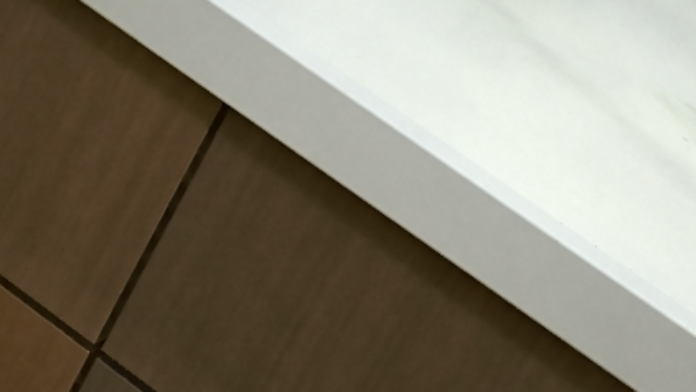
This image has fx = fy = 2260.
Input: please estimate depth for the spot at pixel (28, 364)
Roughly is fine.
Output: About 45 in
Input: please estimate depth for the spot at pixel (231, 191)
Roughly is fine.
Output: About 42 in
Input: please estimate depth for the spot at pixel (472, 175)
Roughly is fine.
Output: About 39 in
Input: please estimate depth for the spot at pixel (157, 280)
Roughly is fine.
Output: About 43 in
